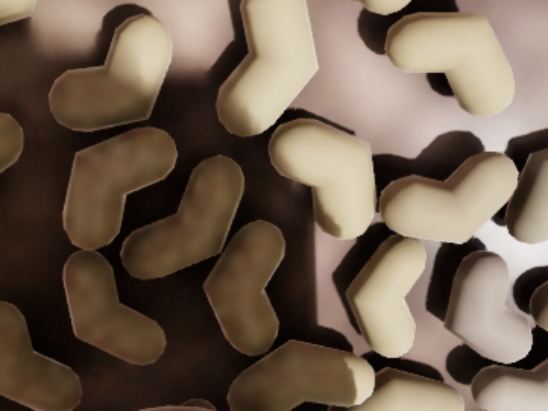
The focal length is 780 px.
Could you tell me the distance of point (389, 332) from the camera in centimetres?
10.6

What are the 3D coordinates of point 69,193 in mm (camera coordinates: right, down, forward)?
(-25, -2, 95)

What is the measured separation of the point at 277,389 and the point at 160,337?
1.7 cm

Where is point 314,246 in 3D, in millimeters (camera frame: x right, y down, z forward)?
(6, 6, 109)

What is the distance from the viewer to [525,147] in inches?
4.25

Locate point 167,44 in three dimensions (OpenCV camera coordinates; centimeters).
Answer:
(-1.3, -1.9, 9.4)

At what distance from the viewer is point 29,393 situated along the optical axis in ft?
0.331

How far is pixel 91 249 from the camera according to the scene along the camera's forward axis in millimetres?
97

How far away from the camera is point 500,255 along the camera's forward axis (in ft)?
0.368

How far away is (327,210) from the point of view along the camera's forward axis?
101mm

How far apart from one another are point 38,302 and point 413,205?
0.052 meters

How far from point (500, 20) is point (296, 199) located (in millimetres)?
33

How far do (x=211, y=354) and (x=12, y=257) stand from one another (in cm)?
3.1

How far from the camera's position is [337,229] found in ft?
0.335

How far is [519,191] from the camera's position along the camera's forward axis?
0.345 feet

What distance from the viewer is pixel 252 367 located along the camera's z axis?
107 millimetres
